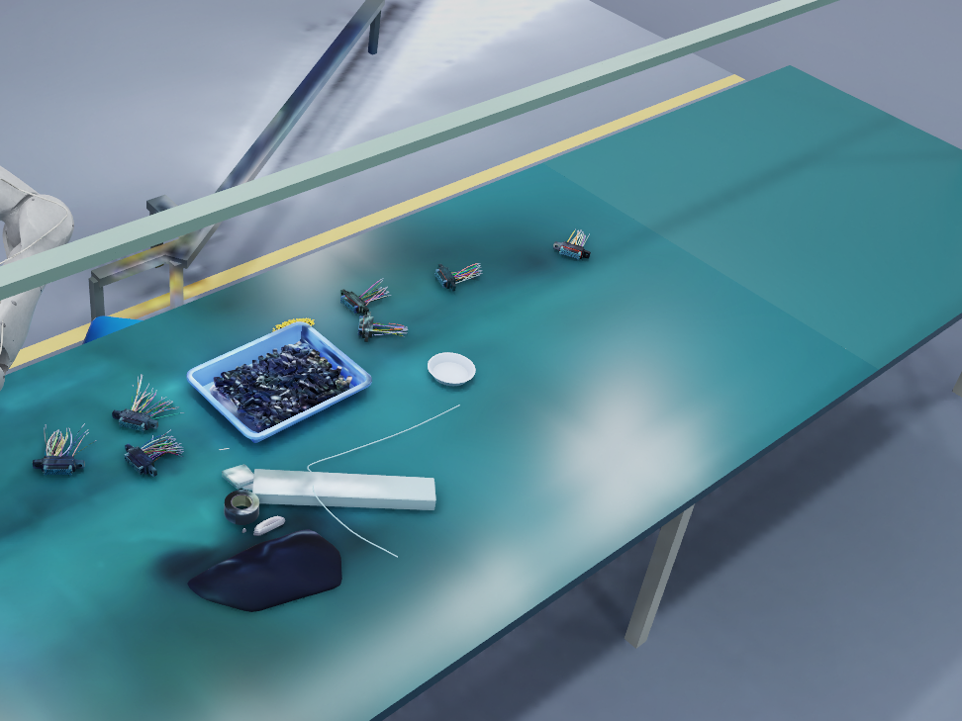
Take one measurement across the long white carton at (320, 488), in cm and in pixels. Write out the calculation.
Physical size ≈ 39.0 cm
Opposite edges: (228, 482), (435, 497)
Size in pixels = √((435 − 228)² + (497 − 482)²) = 208 px
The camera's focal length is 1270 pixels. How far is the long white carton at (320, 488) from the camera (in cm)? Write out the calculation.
Depth = focal length × physical size / size in pixels = 1270 × 39.0 / 208 = 238.1 cm
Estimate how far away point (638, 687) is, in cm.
306.6
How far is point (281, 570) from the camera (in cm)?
224.0
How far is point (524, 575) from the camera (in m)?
2.33
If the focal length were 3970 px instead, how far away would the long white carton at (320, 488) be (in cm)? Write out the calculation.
Depth = focal length × physical size / size in pixels = 3970 × 39.0 / 208 = 744.4 cm
